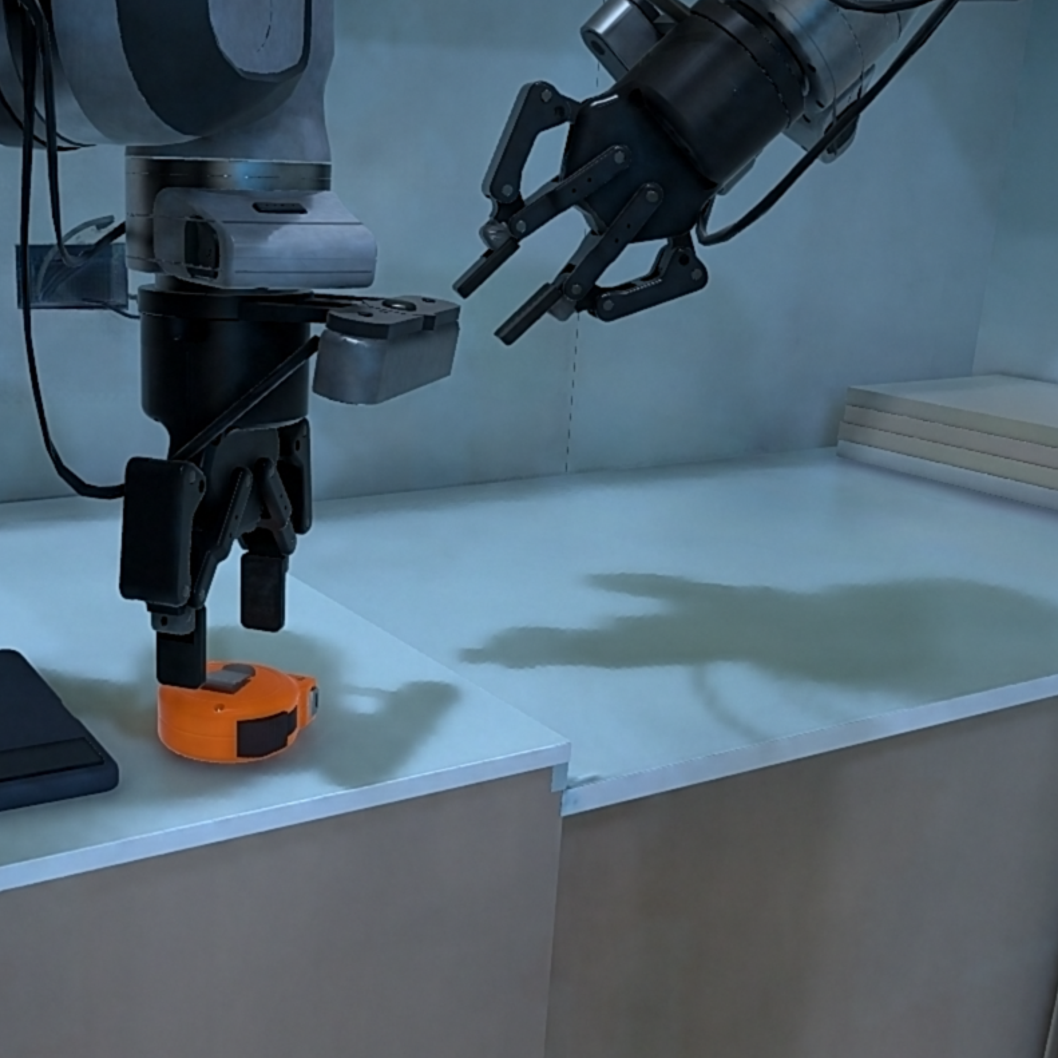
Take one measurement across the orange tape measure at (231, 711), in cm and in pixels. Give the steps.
Real size ≈ 7.9 cm
Edges: (157, 709), (315, 715)
Size in pixels = √((315 - 157)² + (715 - 709)²) = 158 px
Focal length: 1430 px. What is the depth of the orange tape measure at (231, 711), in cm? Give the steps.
Distance = focal length · real size / size in pixels = 1430 · 7.9 / 158 = 71.5 cm
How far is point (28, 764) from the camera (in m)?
0.629
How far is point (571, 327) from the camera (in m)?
1.345
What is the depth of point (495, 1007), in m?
0.730
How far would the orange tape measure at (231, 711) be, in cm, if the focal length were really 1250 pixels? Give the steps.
Distance = focal length · real size / size in pixels = 1250 · 7.9 / 158 = 62.5 cm
